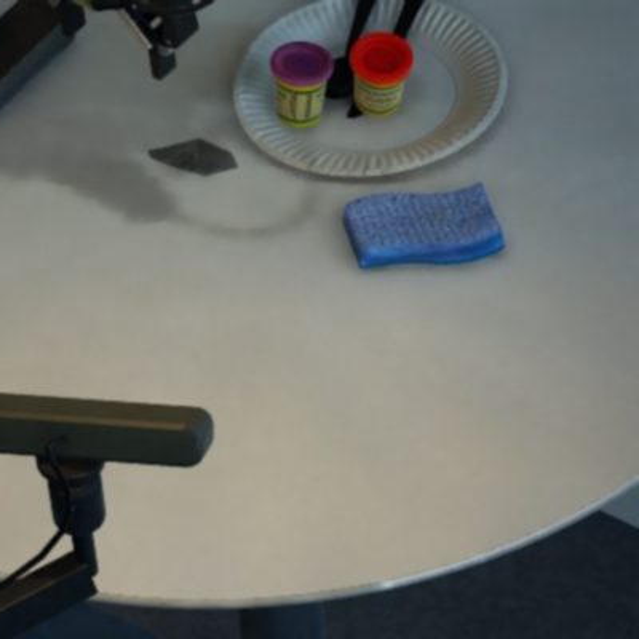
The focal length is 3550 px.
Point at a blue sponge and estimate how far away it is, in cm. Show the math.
Pixel: (373, 234)
Opposite edges: (348, 236), (496, 219)
Size in pixels = sqrt((496 - 348)^2 + (236 - 219)^2) = 149 px
Physical size ≈ 11.7 cm
Depth = focal length * physical size / size in pixels = 3550 * 11.7 / 149 = 278.8 cm
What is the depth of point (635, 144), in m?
2.861
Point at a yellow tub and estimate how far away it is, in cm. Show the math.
Pixel: (288, 98)
Opposite edges: (274, 100), (322, 104)
Size in pixels = sqrt((322 - 274)^2 + (104 - 100)^2) = 48 px
Physical size ≈ 3.9 cm
Depth = focal length * physical size / size in pixels = 3550 * 3.9 / 48 = 288.4 cm
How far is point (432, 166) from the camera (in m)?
2.863
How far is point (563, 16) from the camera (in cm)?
298.4
